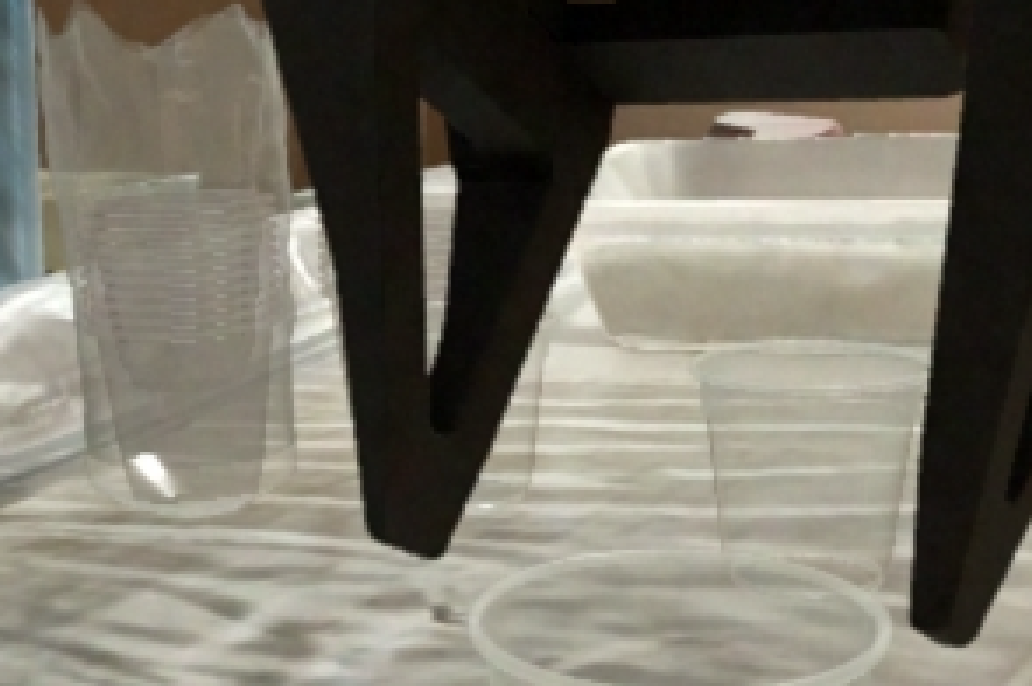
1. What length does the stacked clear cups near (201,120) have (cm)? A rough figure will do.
11 centimetres
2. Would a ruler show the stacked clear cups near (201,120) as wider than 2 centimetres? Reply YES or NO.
YES
